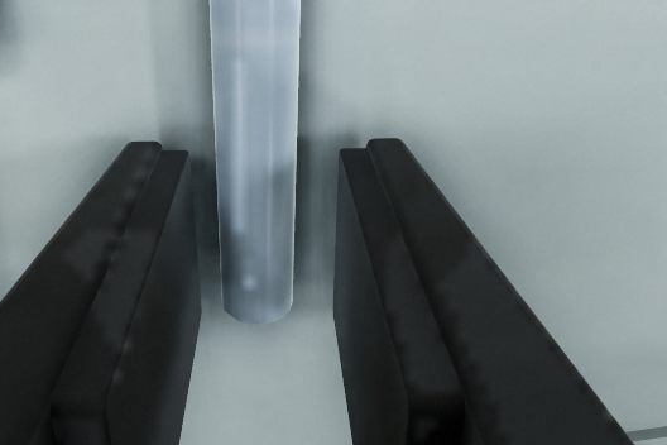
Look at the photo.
in-hand camera vertical offset from the gripper's centerline to pixel (570, 79) ... Up by 2cm.
pixel (570, 79) lateral offset from jaws ... Right by 3cm.
distance, fingertips to pixel (43, 20) ... 3cm.
jaw tip to pixel (190, 49) distance ... 2cm.
